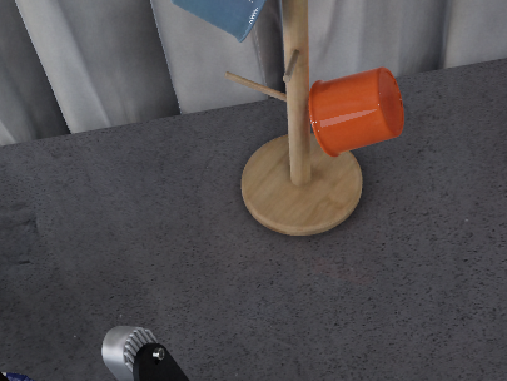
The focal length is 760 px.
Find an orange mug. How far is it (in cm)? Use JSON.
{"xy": [354, 102], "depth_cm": 67.9}
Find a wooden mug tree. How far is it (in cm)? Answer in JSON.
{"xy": [273, 193], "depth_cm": 81.9}
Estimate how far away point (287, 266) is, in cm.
78.9
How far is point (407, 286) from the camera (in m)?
0.763
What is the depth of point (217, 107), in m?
0.905
